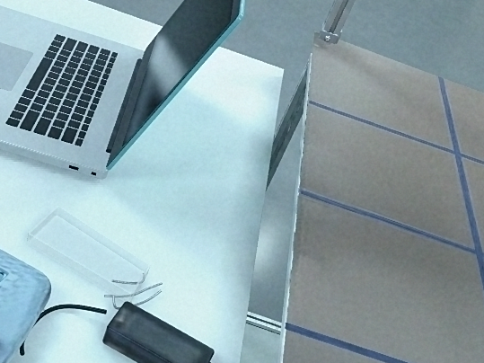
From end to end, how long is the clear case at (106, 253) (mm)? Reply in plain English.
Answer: Maybe 143 millimeters.
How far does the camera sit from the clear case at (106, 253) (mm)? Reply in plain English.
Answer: I'd say 802 millimeters.
